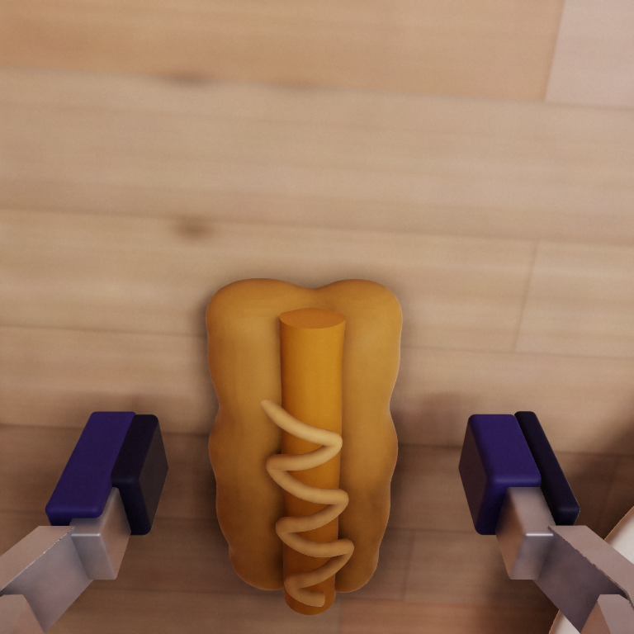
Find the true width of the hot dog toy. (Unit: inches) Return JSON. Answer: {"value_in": 2}
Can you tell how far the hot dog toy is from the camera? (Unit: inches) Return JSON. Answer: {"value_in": 5}
